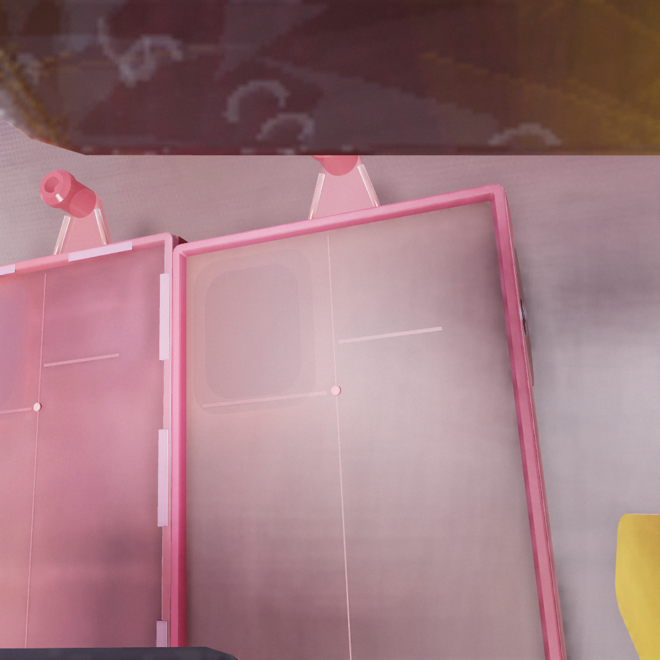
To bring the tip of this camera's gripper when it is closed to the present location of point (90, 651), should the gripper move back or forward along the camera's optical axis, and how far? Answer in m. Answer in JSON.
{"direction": "back", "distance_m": 0.081}

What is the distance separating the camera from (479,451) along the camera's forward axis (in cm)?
12.5

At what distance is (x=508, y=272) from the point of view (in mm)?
129

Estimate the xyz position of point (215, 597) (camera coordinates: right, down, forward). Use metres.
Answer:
(-0.023, 0.053, 0.136)

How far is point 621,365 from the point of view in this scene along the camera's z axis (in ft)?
0.530

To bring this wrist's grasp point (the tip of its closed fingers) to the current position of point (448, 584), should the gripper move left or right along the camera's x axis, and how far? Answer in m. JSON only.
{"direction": "right", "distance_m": 0.025}

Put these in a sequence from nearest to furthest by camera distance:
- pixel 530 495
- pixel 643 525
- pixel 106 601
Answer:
1. pixel 643 525
2. pixel 530 495
3. pixel 106 601

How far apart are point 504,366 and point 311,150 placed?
10.6cm

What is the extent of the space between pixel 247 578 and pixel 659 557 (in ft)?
0.248

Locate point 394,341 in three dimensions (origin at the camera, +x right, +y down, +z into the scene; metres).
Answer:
(0.013, 0.002, 0.135)

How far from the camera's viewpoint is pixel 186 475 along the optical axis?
0.144 m

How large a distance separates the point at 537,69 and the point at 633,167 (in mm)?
166

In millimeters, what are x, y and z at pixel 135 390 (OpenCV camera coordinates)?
(-43, 14, 153)

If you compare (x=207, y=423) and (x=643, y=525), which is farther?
(x=207, y=423)

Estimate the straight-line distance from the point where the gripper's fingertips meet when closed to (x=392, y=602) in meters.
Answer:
0.029

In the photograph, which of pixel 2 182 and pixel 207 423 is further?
pixel 2 182

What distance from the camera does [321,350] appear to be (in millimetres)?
140

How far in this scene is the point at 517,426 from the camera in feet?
0.408

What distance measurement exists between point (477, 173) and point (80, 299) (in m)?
0.106

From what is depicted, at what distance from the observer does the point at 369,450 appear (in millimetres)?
132

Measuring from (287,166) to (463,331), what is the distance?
9.5 centimetres

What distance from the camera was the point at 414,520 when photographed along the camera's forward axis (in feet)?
0.415

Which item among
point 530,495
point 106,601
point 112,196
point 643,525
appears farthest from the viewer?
point 112,196

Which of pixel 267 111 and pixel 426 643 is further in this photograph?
pixel 426 643

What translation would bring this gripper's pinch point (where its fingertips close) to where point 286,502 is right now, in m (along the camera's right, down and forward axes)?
(-0.004, 0.001, 0.030)

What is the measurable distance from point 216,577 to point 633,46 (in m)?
0.133

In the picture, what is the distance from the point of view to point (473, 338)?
0.428 feet
